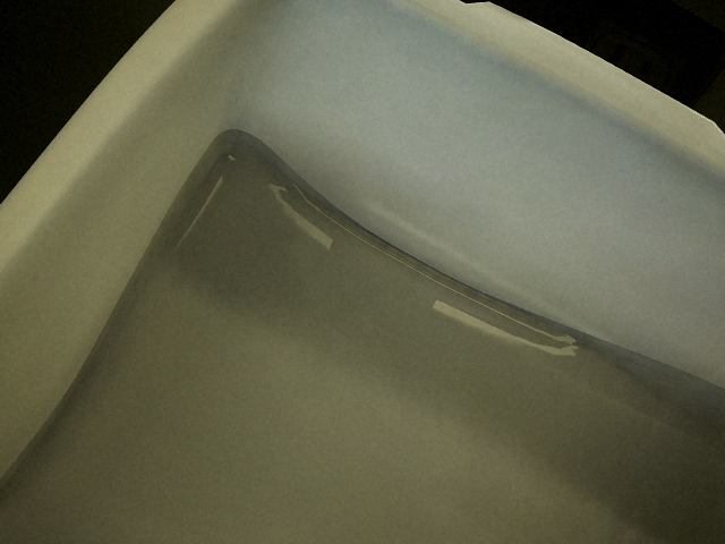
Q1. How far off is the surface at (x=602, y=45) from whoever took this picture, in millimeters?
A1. approximately 812mm

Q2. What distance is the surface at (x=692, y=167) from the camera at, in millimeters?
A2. approximately 666mm

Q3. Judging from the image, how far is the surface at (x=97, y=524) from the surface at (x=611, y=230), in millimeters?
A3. approximately 198mm

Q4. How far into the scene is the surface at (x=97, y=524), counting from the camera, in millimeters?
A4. approximately 670mm

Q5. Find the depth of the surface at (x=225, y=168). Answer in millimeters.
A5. approximately 752mm

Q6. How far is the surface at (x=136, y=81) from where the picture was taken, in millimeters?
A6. approximately 642mm

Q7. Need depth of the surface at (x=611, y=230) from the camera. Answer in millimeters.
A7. approximately 700mm

